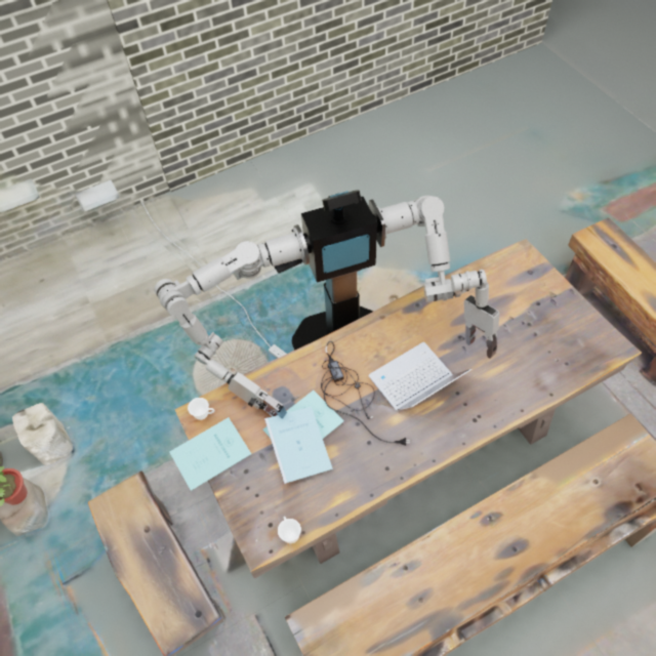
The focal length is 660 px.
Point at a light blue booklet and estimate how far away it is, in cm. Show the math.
Position in the image: (287, 441)
Opposite edges: (288, 412), (308, 476)
Span in pixels = √((308 − 288)² + (476 − 412)²) = 67 px
Real span ≈ 29.3 cm
Distance from the camera = focal length × real span / span in pixels = 660 × 29.3 / 67 = 288.6 cm
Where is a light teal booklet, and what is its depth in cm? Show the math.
Position in the image: (196, 461)
Opposite edges: (180, 471), (239, 435)
Span in pixels = √((239 − 180)² + (471 − 435)²) = 69 px
Real span ≈ 28.8 cm
Distance from the camera = focal length × real span / span in pixels = 660 × 28.8 / 69 = 275.5 cm
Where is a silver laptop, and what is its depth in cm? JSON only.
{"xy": [409, 384], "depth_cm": 299.8}
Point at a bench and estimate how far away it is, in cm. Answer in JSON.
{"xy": [468, 569], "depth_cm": 285.3}
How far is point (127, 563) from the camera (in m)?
2.92
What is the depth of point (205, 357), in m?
2.87
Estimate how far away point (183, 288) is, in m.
2.67
